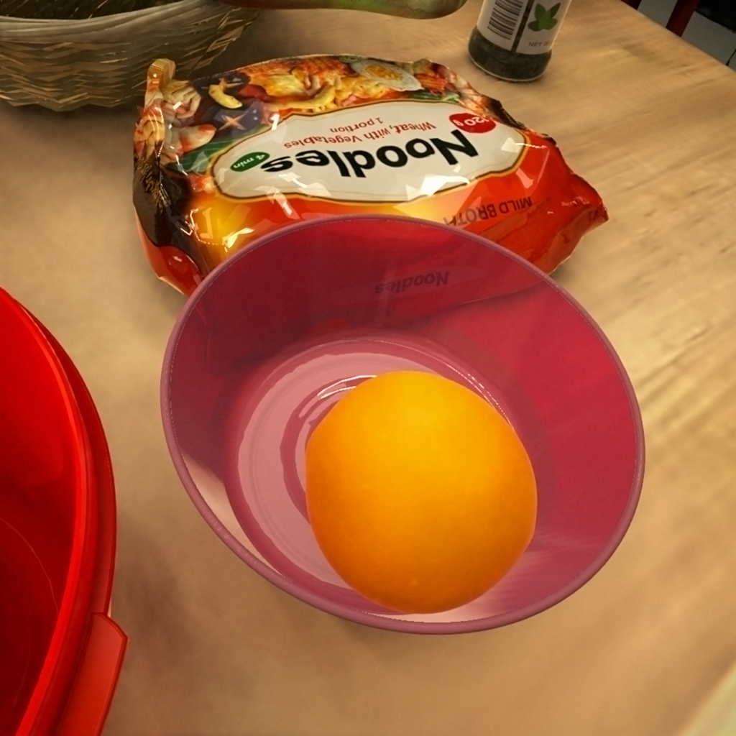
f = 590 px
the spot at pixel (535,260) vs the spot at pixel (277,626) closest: spot at pixel (277,626)
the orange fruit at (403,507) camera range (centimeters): 12
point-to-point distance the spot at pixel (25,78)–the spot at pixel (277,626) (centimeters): 22
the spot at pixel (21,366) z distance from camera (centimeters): 12
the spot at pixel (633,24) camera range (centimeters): 42
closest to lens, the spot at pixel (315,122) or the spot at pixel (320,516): spot at pixel (320,516)
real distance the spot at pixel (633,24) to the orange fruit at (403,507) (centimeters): 45
